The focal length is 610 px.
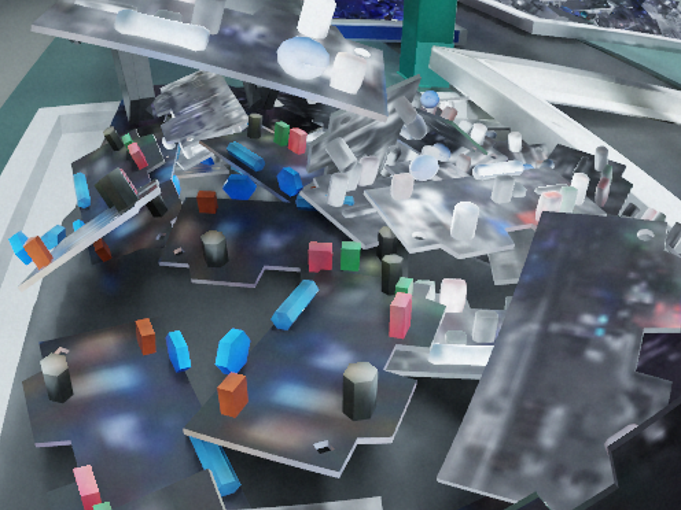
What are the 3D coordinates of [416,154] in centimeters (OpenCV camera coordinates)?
(3.9, -5.1, 30.9)

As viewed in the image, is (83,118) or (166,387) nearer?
(166,387)

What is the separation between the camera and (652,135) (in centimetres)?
48.9

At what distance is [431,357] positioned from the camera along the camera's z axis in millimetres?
156

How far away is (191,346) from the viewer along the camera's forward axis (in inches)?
6.22

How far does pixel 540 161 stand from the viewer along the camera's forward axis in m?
0.31

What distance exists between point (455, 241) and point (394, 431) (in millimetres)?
73

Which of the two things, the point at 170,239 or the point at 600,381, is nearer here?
the point at 600,381

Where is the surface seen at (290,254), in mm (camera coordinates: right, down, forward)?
(-15, 0, 187)

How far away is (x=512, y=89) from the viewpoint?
1.267 ft

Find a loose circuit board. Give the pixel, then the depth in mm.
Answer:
(180, 33), 113 mm

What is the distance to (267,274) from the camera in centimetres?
18.8

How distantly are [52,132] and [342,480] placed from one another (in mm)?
295

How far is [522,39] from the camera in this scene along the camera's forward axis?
0.78 m

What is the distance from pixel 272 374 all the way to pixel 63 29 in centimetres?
8.7

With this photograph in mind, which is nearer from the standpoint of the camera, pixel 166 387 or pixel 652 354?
pixel 166 387

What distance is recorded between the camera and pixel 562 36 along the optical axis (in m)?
0.81

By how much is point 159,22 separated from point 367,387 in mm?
83
